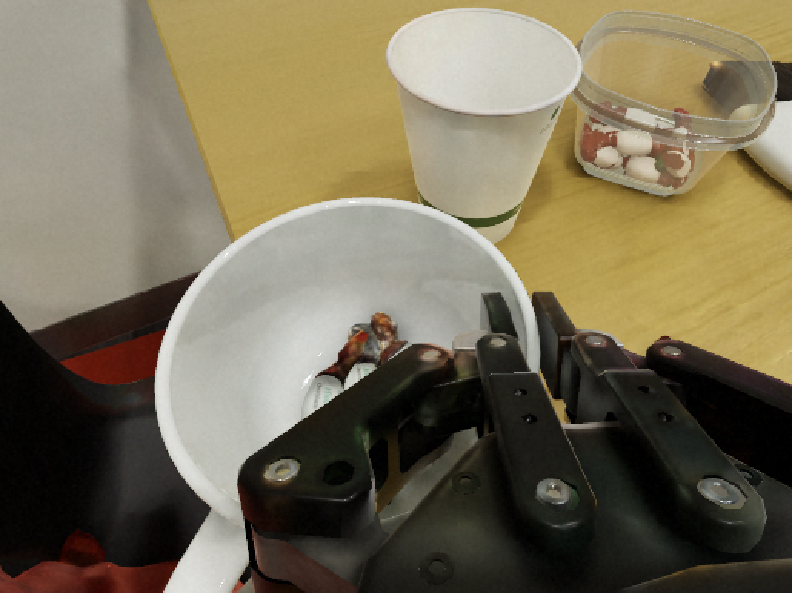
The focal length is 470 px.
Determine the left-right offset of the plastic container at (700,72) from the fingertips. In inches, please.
right by 6.2
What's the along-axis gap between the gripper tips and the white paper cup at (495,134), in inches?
2.2
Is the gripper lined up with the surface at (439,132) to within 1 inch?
No
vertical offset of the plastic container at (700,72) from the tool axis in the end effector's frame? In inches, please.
up by 3.8
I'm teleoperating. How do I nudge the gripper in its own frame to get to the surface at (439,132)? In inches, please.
left by 1.0, up by 2.5, forward by 2.5
